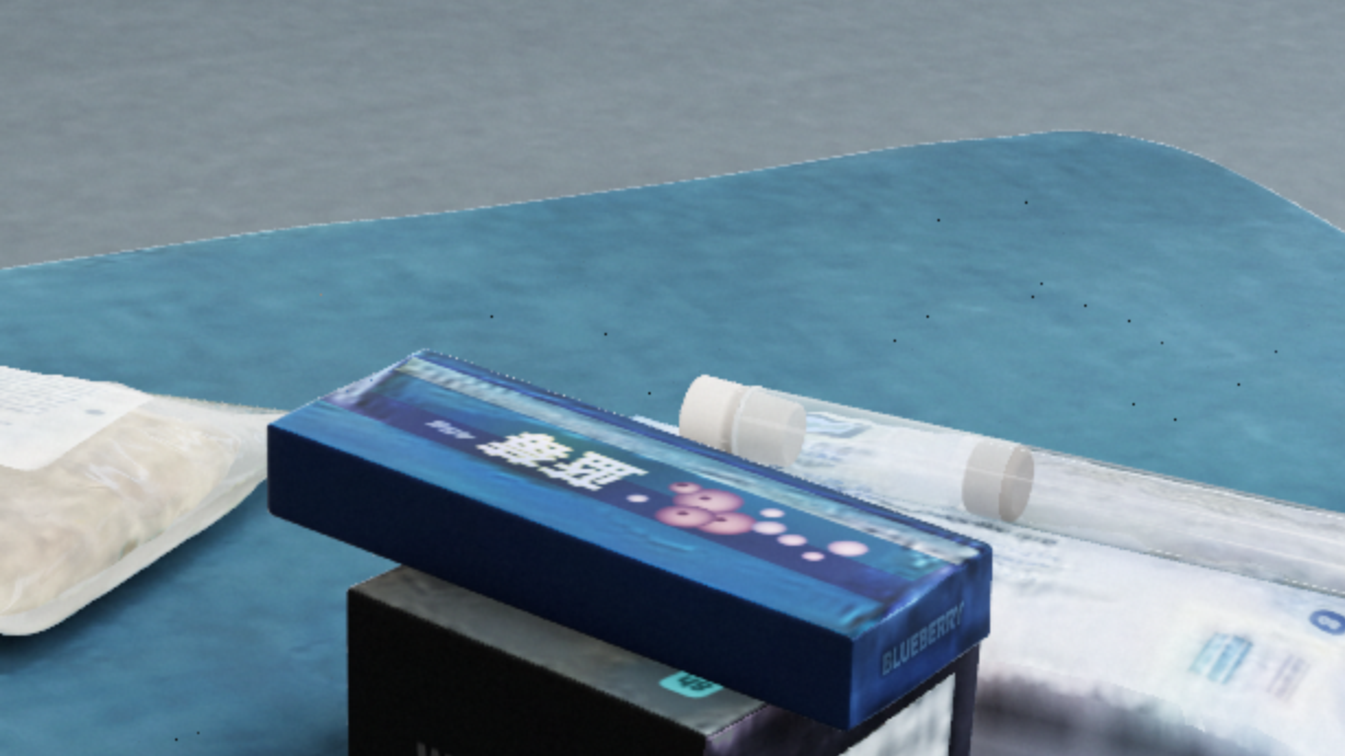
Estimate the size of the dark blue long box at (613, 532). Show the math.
Physical size ≈ 16.8 cm
Edge pixels: (280, 416), (963, 654)
Size in the image = √((963 − 280)² + (654 − 416)²) = 723 px
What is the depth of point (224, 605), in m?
0.988
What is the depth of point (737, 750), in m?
0.796
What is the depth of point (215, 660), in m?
0.961
